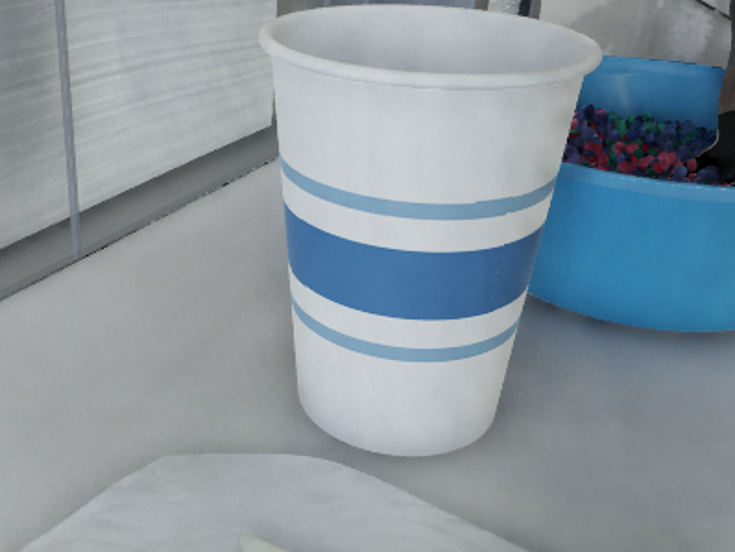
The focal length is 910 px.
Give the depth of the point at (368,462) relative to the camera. 260 millimeters.
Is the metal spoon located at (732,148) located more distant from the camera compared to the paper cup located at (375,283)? Yes.
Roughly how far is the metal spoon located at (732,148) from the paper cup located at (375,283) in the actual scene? 223 millimeters.
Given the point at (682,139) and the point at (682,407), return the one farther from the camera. The point at (682,139).
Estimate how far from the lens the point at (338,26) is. 270 millimeters.
